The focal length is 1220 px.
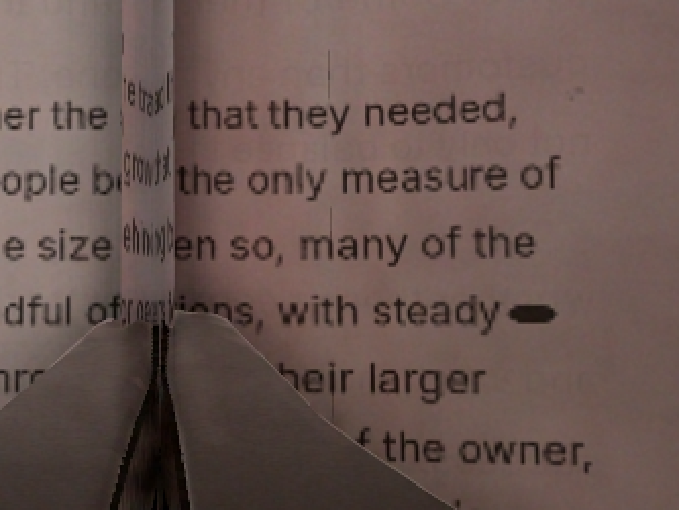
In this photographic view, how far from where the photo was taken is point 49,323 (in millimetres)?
100

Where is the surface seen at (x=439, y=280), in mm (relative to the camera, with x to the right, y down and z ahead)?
(8, 2, 102)

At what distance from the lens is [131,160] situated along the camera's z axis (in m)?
0.090

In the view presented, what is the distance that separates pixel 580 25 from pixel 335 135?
21mm

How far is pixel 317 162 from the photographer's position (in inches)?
4.05

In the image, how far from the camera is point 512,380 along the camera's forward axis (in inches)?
3.97

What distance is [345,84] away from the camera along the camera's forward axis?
0.103m

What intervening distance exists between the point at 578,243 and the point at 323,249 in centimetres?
2.0

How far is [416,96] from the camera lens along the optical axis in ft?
0.337

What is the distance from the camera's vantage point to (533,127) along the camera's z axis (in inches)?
4.01

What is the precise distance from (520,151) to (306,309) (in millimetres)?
22

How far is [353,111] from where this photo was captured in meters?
0.103

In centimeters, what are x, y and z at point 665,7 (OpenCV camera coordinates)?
(2.6, -2.0, 10.1)

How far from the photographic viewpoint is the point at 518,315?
0.101 metres

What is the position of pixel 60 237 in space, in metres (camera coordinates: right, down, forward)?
(-0.023, -0.001, 0.100)
